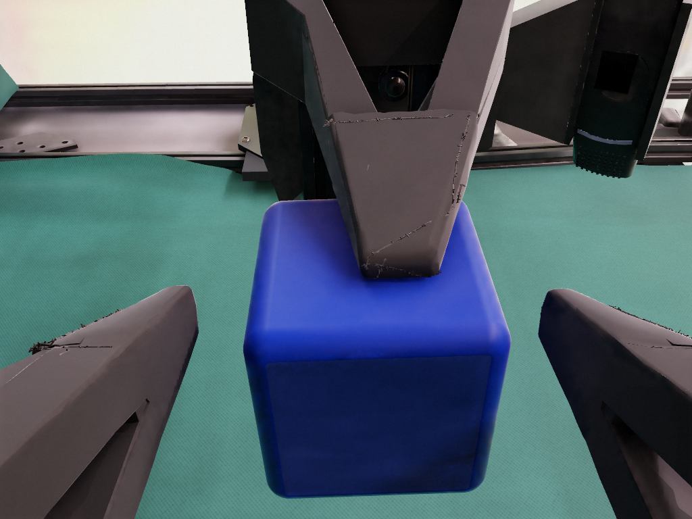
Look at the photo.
Along the camera's viewing axis, the blue block at (362,419) is 9.5 centimeters out.
A string stretched from the blue block at (362,419) to the surface at (317,115) would measure 5.9 centimeters.
The surface at (140,515) is at a depth of 30.4 centimeters.
As far as I can tell, the surface at (505,516) is 30.1 centimeters from the camera.
